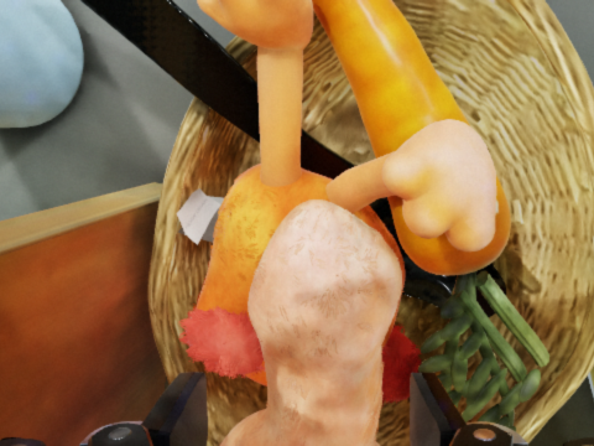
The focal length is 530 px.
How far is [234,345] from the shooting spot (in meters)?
0.188

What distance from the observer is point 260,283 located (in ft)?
0.580

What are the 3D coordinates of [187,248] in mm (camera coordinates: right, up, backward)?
(-47, -11, -230)

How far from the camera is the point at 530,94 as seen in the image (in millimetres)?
190

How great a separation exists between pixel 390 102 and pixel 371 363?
83mm

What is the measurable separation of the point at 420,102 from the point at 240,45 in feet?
0.233

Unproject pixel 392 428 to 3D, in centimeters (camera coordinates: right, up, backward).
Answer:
(4.4, -9.5, -24.3)

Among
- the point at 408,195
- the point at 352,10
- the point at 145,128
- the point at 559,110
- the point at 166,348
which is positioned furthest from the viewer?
the point at 145,128

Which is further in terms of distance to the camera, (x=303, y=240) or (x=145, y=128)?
(x=145, y=128)

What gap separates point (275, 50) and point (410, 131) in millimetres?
49

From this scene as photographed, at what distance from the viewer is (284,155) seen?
179 millimetres

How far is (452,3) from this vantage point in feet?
0.586

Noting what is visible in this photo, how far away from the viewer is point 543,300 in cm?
21.2

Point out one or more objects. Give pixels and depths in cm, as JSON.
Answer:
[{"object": "plush bird", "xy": [335, 340], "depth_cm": 16.2}, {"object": "orange toy carrot", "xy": [418, 248], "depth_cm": 17.8}]

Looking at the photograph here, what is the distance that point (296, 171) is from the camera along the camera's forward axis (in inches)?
7.24

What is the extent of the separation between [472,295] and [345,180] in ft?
0.207

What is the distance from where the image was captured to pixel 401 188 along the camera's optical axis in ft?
0.403

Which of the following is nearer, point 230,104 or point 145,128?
point 230,104
